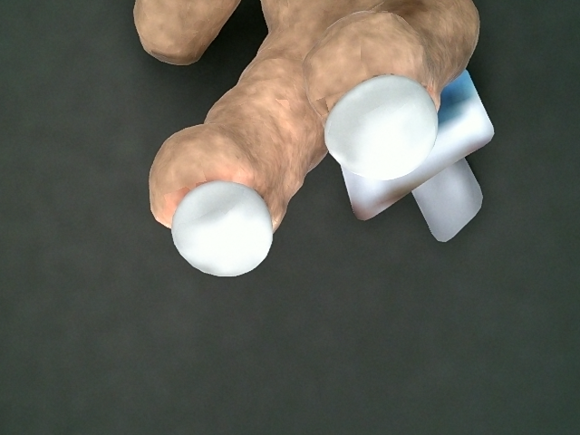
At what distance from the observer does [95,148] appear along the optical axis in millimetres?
596

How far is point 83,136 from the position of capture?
0.596 meters

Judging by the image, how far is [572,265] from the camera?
1.931ft

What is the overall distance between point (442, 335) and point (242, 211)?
3.16 inches

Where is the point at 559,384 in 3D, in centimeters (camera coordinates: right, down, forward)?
(6.1, 3.8, 58.5)

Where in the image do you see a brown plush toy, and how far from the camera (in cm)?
(416, 75), 51.8 cm

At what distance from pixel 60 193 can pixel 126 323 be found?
0.034m

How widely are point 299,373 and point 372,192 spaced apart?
0.045m

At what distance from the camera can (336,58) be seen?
516 millimetres

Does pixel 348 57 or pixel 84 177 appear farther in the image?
pixel 84 177

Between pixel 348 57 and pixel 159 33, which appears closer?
pixel 348 57

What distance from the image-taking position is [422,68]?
521 mm

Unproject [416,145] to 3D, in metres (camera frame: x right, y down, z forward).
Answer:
(0.026, -0.015, 0.526)

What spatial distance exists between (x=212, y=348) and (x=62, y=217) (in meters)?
0.045

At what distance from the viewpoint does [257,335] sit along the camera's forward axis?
0.589 meters

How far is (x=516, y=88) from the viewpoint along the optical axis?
0.594 metres

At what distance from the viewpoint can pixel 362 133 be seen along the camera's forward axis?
20.35 inches
